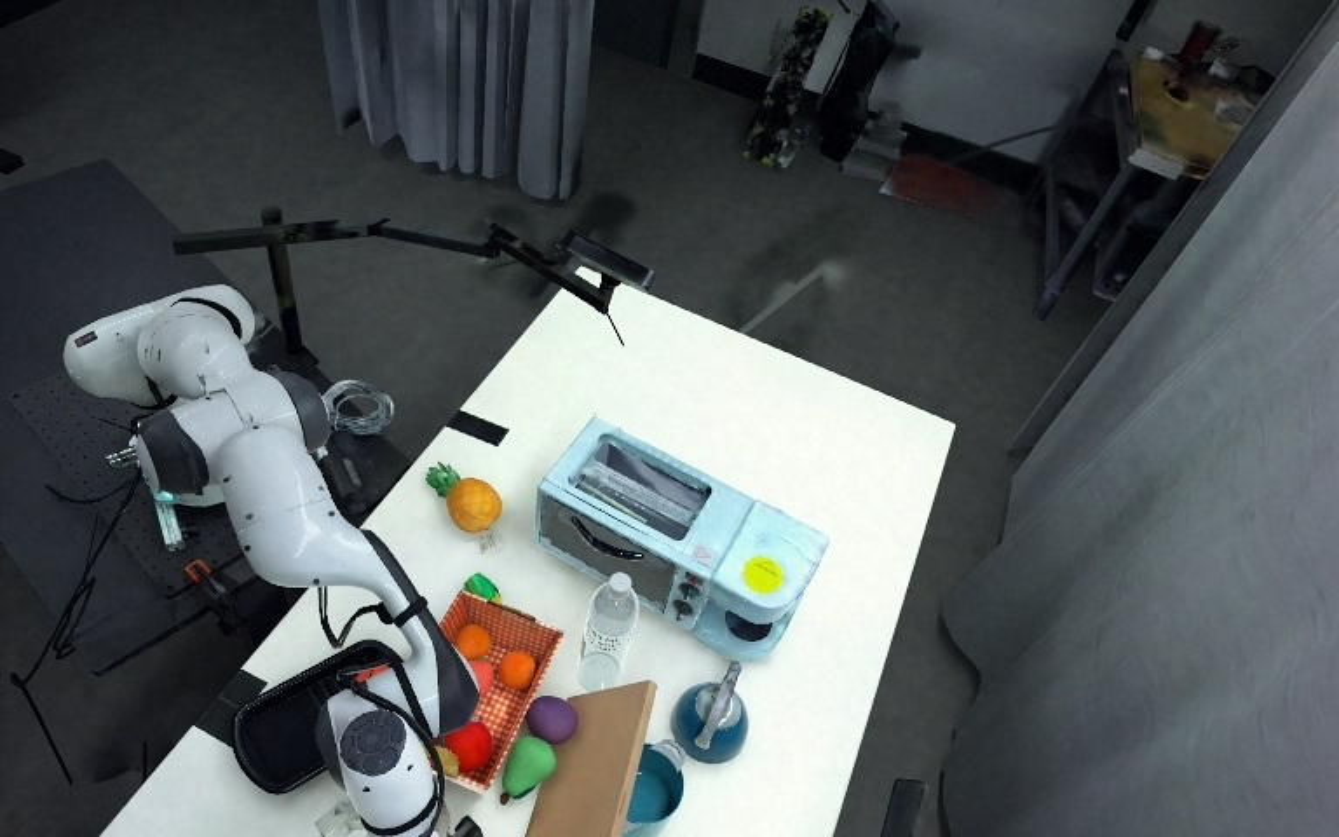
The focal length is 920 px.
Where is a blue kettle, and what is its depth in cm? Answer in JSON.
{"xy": [733, 738], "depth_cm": 140.5}
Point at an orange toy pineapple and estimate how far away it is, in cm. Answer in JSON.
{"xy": [475, 496], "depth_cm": 158.2}
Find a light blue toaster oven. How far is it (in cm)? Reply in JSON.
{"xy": [740, 598], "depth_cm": 141.3}
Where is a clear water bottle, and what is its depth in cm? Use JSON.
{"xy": [600, 630], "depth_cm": 131.6}
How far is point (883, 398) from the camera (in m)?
2.020
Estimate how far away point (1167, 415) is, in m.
1.794
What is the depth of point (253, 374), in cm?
115.6
